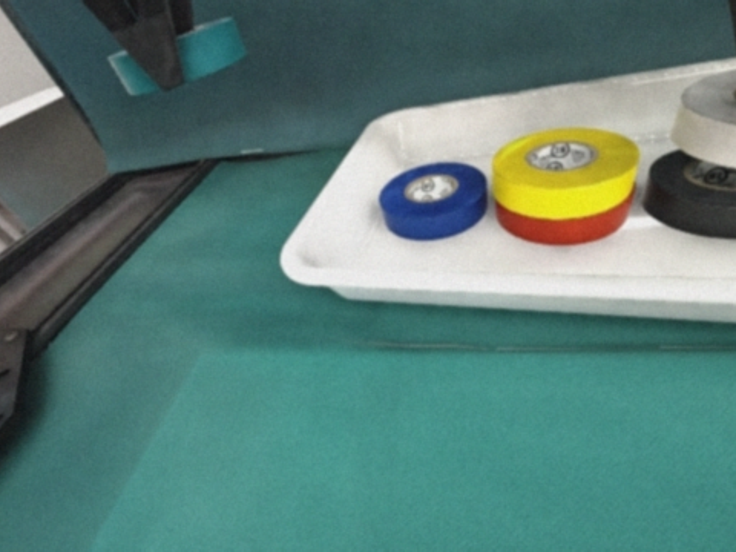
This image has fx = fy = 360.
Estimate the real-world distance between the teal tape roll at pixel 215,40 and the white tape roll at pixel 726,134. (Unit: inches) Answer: Roughly 9.8 inches in a straight line.
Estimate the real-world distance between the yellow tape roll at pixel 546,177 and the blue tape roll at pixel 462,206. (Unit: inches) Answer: Roughly 2.0 inches in a straight line.
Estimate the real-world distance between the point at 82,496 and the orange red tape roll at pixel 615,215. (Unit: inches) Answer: Roughly 11.5 inches in a straight line.
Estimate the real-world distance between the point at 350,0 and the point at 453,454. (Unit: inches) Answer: Roughly 15.0 inches in a straight line.
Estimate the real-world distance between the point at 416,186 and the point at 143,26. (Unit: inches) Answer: Roughly 7.2 inches in a straight line.
